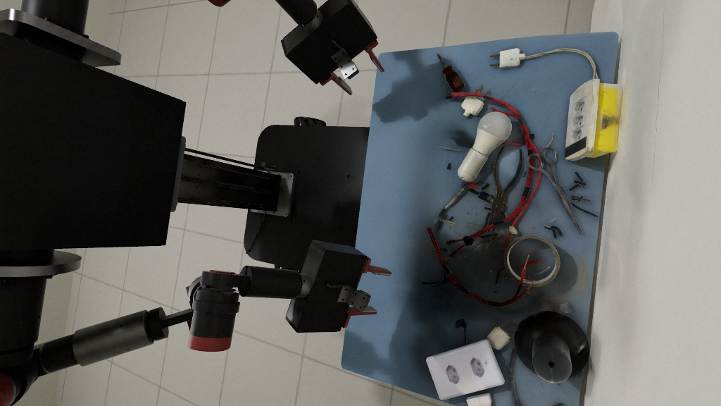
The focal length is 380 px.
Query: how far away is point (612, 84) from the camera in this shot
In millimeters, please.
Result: about 582 mm
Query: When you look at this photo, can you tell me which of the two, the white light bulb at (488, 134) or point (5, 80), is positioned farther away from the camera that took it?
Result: the white light bulb at (488, 134)
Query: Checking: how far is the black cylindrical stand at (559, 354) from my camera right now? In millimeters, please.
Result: about 550 mm
